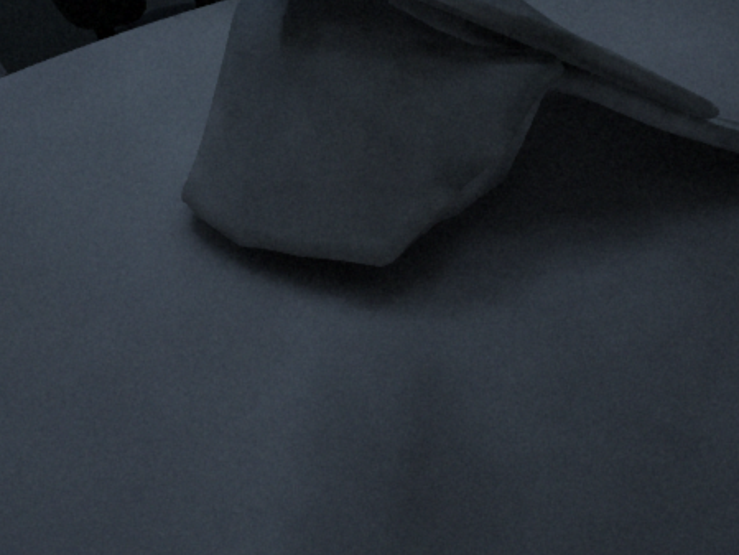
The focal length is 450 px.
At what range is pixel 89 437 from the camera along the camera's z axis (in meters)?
0.121

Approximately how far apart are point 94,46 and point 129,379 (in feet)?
1.497

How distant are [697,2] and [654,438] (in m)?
0.249

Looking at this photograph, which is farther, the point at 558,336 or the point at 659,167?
the point at 659,167

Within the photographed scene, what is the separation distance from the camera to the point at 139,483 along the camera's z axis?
0.108 m

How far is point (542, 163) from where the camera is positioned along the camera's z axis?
166 millimetres

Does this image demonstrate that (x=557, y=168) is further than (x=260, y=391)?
Yes

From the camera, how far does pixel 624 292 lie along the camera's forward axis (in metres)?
0.120

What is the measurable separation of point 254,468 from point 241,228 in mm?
78

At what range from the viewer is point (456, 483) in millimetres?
95

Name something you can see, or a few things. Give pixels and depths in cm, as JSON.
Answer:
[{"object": "white towel", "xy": [359, 114], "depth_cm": 13.1}]

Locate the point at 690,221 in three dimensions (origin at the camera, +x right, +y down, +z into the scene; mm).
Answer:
(92, -16, 132)

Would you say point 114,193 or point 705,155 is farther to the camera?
point 114,193

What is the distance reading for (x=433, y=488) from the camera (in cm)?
9.5

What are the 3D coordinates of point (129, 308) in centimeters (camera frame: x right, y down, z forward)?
(-8.3, 1.1, 15.5)

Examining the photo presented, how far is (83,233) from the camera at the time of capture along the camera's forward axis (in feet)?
0.647

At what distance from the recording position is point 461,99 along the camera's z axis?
124mm

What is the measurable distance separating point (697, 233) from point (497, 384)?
7.5 cm
